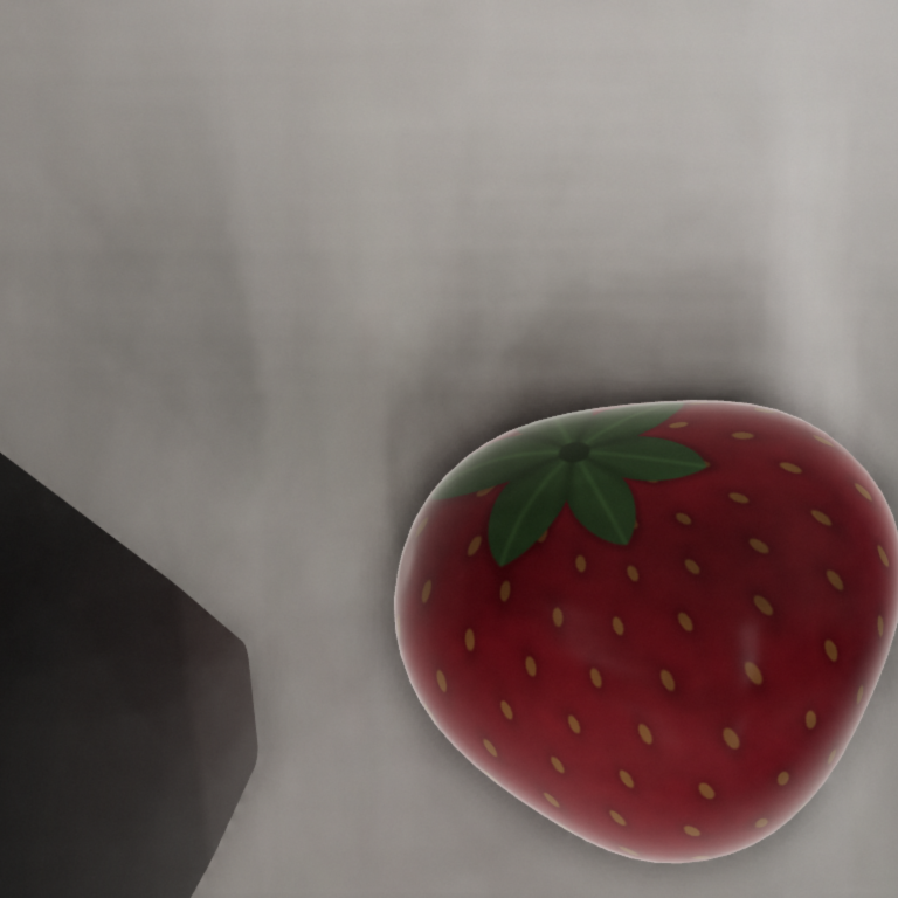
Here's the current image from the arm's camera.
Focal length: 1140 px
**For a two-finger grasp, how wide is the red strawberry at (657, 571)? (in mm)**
45 millimeters

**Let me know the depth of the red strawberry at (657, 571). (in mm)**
98 millimeters

